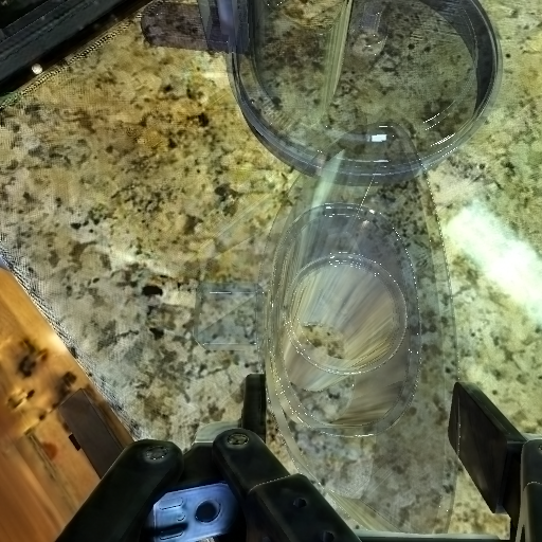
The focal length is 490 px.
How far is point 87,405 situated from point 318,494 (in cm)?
112.5

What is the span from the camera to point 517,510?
0.121 metres

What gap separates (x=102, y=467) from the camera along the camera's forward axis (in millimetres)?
1062

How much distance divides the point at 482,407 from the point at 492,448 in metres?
0.013

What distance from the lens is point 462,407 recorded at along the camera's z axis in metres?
0.155

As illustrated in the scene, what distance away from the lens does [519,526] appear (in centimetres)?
10.1

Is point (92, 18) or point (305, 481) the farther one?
point (92, 18)

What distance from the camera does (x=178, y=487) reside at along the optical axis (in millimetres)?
108

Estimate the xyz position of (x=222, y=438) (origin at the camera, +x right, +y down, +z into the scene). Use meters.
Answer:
(-0.011, 0.040, 0.116)

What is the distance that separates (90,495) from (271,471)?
0.120ft

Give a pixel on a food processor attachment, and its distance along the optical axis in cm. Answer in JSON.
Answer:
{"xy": [383, 318], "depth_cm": 17.7}

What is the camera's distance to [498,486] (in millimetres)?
129

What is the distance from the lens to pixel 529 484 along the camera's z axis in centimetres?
9.9

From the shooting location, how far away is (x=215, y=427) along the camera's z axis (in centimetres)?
13.1

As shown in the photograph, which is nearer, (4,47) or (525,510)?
(525,510)

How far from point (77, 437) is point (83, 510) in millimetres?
1113

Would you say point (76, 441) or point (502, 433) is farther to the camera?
point (76, 441)

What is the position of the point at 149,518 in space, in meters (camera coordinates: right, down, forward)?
(-0.027, 0.055, 0.108)
